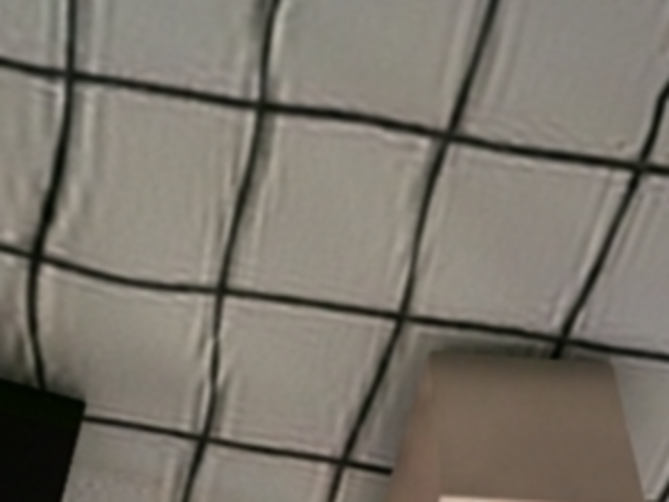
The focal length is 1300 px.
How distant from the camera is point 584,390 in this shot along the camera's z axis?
0.283 metres

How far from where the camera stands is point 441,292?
27.8 centimetres

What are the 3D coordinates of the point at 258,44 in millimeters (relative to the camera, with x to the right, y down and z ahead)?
(-14, -38, 239)

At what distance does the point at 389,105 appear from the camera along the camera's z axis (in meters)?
0.247

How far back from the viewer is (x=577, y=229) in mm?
267

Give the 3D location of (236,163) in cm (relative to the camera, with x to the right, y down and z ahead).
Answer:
(-1.9, -1.7, 25.6)

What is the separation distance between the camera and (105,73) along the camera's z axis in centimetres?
24.3

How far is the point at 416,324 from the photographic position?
28.4cm

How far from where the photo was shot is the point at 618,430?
274 millimetres

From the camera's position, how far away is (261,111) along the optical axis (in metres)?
0.249

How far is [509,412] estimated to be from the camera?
0.275 metres

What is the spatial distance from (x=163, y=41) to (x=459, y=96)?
57mm

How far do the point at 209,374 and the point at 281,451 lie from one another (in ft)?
0.095

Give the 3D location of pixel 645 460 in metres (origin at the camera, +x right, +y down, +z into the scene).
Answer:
(0.072, 0.048, 0.311)
